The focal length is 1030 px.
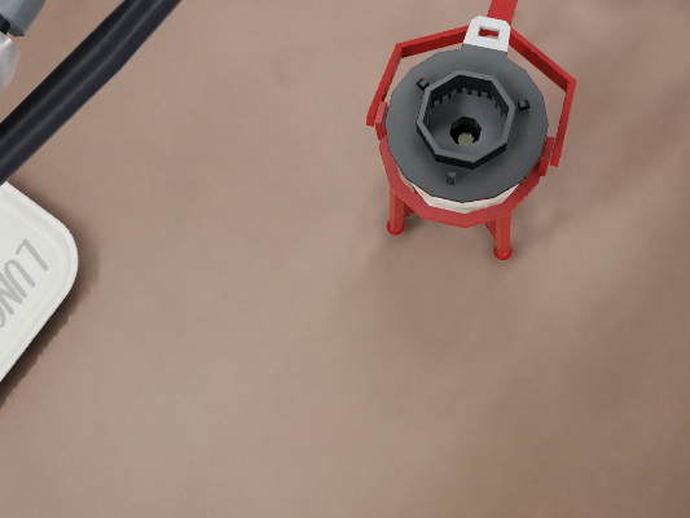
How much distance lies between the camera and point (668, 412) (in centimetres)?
58.1

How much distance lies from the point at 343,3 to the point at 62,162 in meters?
0.206

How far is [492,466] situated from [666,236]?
168mm

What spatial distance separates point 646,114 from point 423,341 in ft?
0.628

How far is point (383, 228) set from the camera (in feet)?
2.035

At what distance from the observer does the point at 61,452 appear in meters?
0.612

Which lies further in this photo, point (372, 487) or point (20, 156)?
point (372, 487)

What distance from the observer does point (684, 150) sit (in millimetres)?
611

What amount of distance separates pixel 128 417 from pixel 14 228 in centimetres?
14.1

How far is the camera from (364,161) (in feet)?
2.069

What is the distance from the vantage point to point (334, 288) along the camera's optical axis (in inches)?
24.24

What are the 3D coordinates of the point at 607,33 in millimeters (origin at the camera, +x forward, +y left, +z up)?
(632, -161, 139)

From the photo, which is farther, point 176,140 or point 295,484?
point 176,140

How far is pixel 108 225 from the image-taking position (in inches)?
25.16

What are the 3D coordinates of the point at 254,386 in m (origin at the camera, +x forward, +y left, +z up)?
(0.608, 0.054, -0.076)

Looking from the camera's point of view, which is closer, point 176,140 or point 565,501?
point 565,501

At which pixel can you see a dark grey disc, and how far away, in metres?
[416, 127], 0.510 metres

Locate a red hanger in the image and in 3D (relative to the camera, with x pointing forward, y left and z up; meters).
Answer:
[500,213], at (0.527, -0.080, 0.024)

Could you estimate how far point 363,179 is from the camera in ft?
2.061
